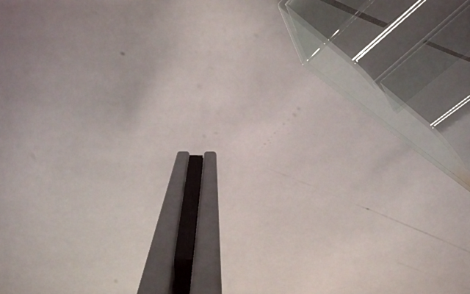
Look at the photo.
Input: The gripper should point straight at the point at (227,223). How far must it move in each in-plane direction (mm)?
Output: right: 9 millimetres; down: 74 millimetres
Input: Distance from the end of the fingers to the point at (44,130), please. Use mm.
Output: 82 millimetres
Input: Estimate how far the point at (247,148) sits to the left or right of the gripper tips. Use mm.
Output: right: 19 millimetres
